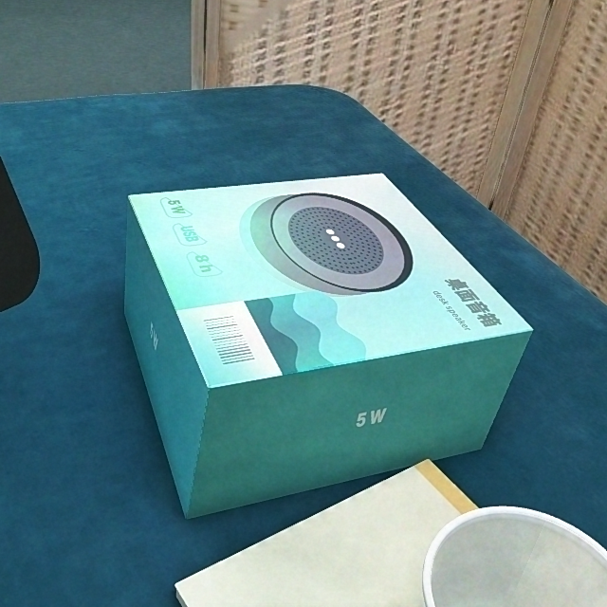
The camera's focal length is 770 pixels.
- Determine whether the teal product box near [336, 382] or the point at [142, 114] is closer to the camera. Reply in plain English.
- It looks like the teal product box near [336, 382] is nearer.
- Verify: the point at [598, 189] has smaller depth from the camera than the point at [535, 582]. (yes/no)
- no
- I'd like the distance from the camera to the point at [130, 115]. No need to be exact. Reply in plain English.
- The depth is 28 in.
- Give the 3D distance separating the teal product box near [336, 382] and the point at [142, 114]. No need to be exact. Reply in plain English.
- ~18 in
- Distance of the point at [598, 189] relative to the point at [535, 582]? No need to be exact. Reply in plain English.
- That's roughly 27 in.
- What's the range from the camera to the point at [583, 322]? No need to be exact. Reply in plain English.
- 21 in or so.
